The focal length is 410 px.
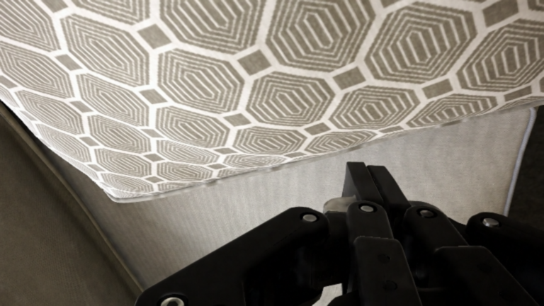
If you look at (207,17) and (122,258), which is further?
(122,258)

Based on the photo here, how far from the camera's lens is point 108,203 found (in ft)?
2.20

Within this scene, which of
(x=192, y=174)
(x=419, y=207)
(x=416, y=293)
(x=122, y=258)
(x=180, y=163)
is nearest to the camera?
(x=416, y=293)

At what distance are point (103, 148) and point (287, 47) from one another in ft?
0.57

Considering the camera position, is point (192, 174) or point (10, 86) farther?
point (192, 174)

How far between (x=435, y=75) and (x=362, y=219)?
112 mm

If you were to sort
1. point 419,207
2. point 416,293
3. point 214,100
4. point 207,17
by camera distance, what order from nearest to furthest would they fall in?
point 416,293 < point 419,207 < point 207,17 < point 214,100

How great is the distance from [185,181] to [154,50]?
167mm

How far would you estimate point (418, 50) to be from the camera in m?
0.18

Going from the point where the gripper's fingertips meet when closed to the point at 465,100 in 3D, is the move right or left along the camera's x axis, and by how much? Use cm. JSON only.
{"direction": "right", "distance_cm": 6.3}

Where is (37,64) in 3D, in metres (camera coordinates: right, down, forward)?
(-0.129, -0.048, 0.227)

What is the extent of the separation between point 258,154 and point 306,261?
15.4cm

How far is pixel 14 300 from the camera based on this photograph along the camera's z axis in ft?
1.88

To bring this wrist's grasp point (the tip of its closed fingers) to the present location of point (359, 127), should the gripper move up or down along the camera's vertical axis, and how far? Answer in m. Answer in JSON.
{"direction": "up", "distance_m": 0.028}

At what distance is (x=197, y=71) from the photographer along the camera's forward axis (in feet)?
0.64

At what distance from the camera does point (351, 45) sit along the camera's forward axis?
0.18 m

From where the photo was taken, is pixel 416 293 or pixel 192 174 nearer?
pixel 416 293

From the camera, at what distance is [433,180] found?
0.43 m

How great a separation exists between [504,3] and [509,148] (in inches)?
10.70

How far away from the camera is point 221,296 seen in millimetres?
84

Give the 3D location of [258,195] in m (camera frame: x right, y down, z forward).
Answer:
(-0.017, 0.054, 0.519)

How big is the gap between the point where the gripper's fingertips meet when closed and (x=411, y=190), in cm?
29.9

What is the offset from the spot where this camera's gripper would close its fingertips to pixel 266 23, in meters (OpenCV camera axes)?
(-0.040, -0.067, 0.004)

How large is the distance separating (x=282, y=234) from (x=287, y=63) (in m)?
0.10

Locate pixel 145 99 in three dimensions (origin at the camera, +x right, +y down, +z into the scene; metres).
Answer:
(-0.069, -0.029, 0.225)

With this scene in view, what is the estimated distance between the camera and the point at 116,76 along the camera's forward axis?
0.21 m

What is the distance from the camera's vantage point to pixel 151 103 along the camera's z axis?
0.742 feet
